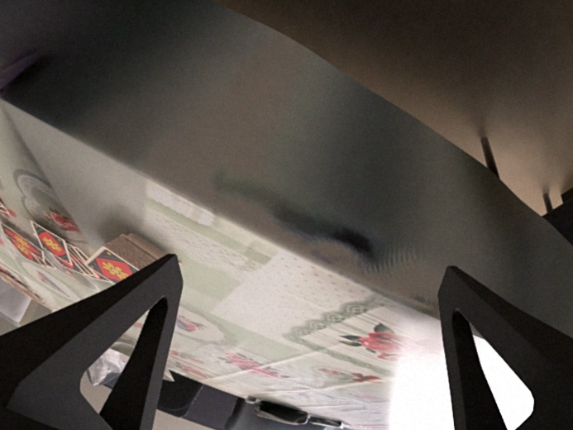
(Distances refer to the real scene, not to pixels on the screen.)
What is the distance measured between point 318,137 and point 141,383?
11.00 inches

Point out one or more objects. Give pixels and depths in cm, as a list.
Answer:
- black rounded case (262, 408): 96.2 cm
- card (102, 260): 30.9 cm

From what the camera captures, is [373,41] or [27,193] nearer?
[27,193]

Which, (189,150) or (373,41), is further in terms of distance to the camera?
(373,41)

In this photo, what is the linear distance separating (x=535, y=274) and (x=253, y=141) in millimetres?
403

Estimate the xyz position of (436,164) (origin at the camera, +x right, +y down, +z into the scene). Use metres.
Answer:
(0.177, -0.059, 0.402)

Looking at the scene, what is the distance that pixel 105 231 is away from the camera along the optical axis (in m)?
0.334

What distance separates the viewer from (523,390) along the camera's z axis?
43.3cm

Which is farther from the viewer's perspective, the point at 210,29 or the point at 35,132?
the point at 210,29

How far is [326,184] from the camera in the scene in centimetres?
31.0

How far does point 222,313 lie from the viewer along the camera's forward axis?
420 mm

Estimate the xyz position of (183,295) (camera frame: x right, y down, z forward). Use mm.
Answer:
(-122, 94, 409)

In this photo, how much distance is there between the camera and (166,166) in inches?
9.74

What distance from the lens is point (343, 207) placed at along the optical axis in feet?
1.006

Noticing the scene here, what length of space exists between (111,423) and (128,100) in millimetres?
240

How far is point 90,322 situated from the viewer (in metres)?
0.068

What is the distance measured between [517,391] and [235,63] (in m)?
0.597

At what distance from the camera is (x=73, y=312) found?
0.232ft
